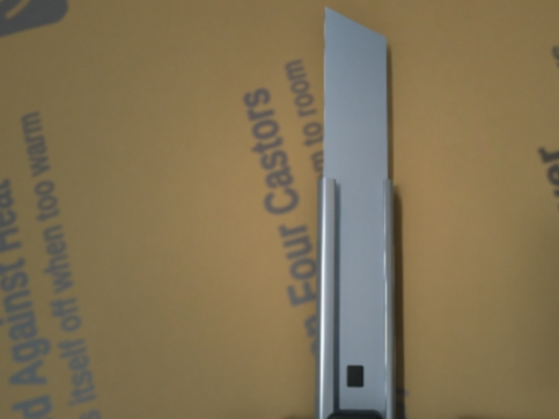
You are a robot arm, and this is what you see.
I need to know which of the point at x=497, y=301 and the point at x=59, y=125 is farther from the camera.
The point at x=59, y=125 is further away.
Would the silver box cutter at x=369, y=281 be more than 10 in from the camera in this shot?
Nope.
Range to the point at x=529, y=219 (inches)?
Roughly 4.6 in.
